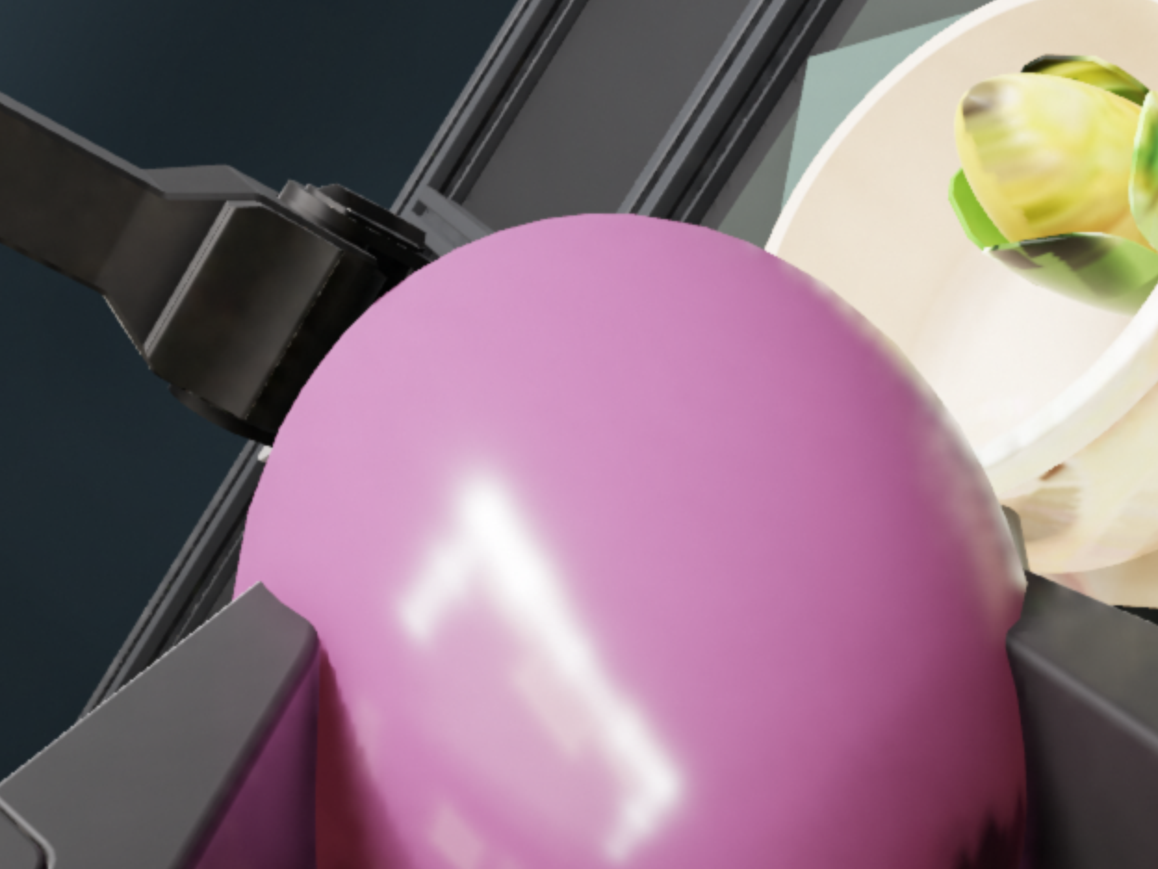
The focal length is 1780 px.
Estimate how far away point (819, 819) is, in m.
0.079
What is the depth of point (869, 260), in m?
0.430
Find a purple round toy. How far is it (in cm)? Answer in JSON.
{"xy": [683, 760], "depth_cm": 8.0}
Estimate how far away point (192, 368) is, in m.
0.574
